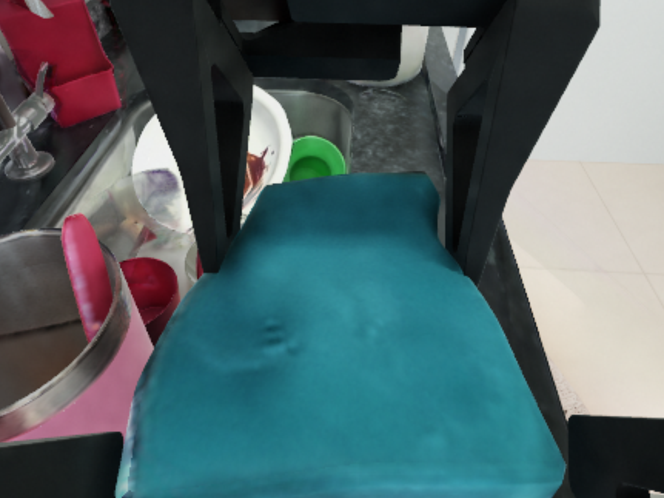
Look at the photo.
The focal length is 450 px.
<question>Checking: how far is the red handled spoon at x=94, y=304 from my camera right now? A rough figure will do.</question>
<answer>20 centimeters</answer>
<question>which of the point at x=291, y=245 and the blue sponge at x=415, y=363 does the camera see from farther away</question>
<answer>The point at x=291, y=245</answer>
<question>the depth at the point at x=40, y=53? A rough figure will do.</question>
<answer>50 centimeters</answer>
<question>I'm trying to tell which is farther from the camera, the point at x=139, y=366 or the point at x=458, y=270.</question>
<answer>The point at x=139, y=366</answer>
<question>Depth of the point at x=253, y=430 from the viewer? A rough figure will do.</question>
<answer>8 centimeters</answer>
